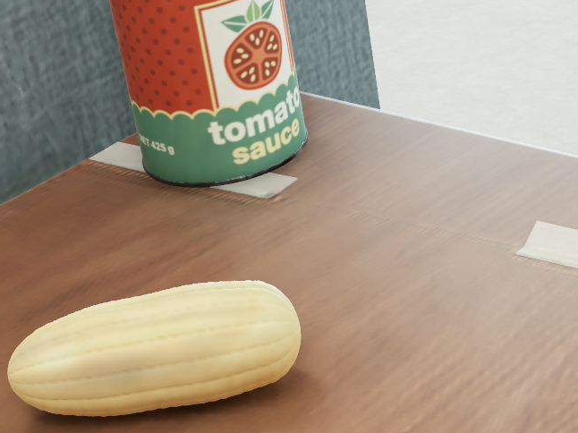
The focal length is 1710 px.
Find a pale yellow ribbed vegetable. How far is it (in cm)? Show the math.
Position in the image: (76, 360)
Edge pixels: (8, 375), (299, 326)
Size in the image = √((299 − 8)² + (375 − 326)²) = 295 px
Actual size ≈ 8.7 cm
Depth = focal length × actual size / size in the image = 1710 × 8.7 / 295 = 50.4 cm
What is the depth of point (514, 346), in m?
0.50
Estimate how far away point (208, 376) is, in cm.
49.1
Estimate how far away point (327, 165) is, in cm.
63.3
